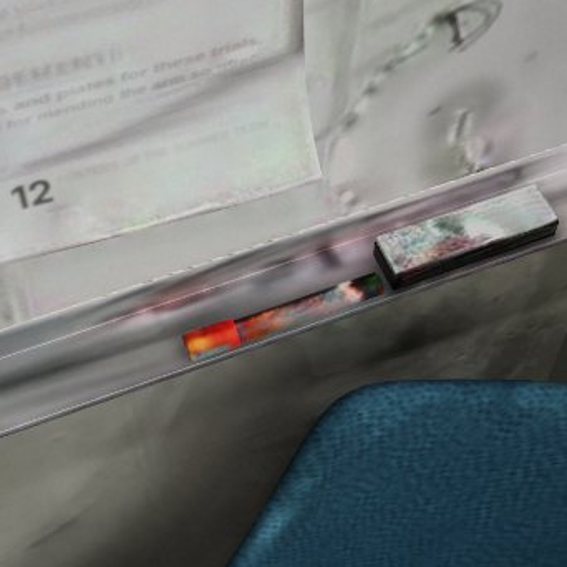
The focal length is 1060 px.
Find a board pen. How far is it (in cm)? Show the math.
Location: (317, 300)
Endpoints: (185, 348), (381, 280)
Size in pixels = sqrt((381 - 185)**2 + (348 - 280)**2) = 207 px
Physical size ~ 14.5 cm
Depth = focal length * physical size / size in pixels = 1060 * 14.5 / 207 = 74.3 cm
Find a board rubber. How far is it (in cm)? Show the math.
Location: (494, 219)
Endpoints: (379, 265), (553, 207)
Size in pixels = sqrt((553 - 379)**2 + (265 - 207)**2) = 183 px
Physical size ~ 13.3 cm
Depth = focal length * physical size / size in pixels = 1060 * 13.3 / 183 = 77.0 cm
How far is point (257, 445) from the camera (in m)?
1.056
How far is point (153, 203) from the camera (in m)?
0.595
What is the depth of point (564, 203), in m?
0.784
